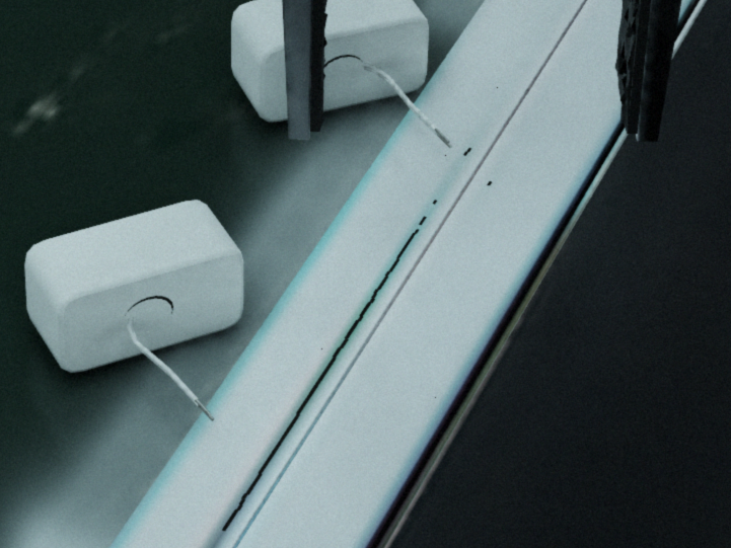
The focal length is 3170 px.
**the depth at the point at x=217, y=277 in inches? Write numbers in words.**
Twenty-four inches.

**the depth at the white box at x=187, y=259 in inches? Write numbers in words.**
Twenty-four inches.

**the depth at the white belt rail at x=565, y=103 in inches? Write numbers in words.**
Twenty-seven inches.

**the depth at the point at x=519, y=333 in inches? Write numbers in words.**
Twenty-five inches.

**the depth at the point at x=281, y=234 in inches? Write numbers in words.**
Twenty-five inches.

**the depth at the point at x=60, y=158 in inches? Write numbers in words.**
Twenty-six inches.

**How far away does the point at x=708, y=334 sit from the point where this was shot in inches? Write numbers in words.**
Twenty-five inches.

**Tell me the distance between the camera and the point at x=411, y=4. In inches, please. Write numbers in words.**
Twenty-six inches.

